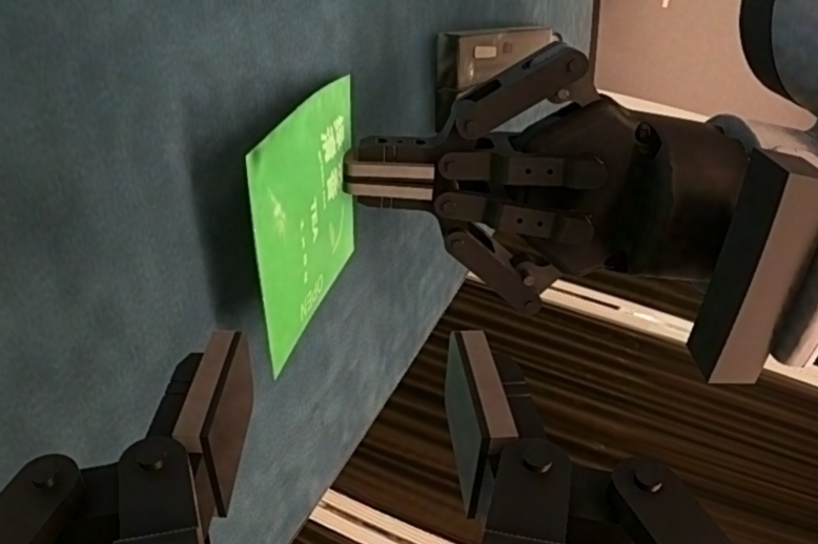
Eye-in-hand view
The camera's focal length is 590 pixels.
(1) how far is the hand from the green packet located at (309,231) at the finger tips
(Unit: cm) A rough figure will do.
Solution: 9 cm
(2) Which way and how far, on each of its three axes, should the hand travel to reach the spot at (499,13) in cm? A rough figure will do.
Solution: 11 cm right; 7 cm up; 35 cm forward
